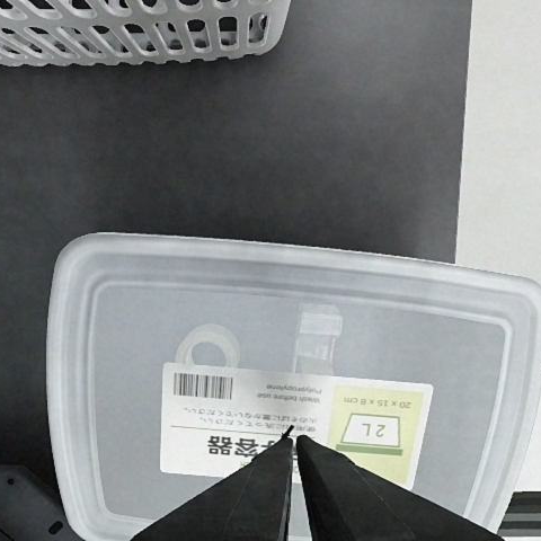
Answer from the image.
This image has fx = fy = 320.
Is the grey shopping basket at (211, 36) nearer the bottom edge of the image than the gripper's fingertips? Nope.
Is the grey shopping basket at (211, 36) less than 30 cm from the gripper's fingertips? Yep.
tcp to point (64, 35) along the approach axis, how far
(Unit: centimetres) 5.0 cm.
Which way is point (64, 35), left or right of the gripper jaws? Left.
